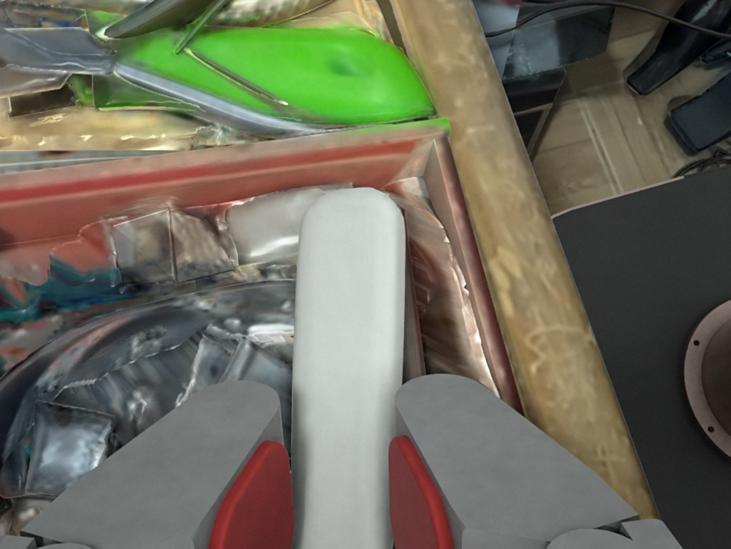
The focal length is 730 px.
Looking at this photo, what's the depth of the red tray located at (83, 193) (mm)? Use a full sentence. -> Along the camera's viewing axis, the red tray located at (83, 193) is 184 mm out.
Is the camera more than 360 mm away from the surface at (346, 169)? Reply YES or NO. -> NO
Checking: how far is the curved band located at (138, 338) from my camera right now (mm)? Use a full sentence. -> The distance from the camera to the curved band located at (138, 338) is 182 mm.
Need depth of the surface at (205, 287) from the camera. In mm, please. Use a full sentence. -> Seen from the camera, the surface at (205, 287) lies at a depth of 191 mm.
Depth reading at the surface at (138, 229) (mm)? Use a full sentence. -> The surface at (138, 229) is at a depth of 185 mm.
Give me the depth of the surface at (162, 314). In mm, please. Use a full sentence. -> Measured from the camera, the surface at (162, 314) is 181 mm away.
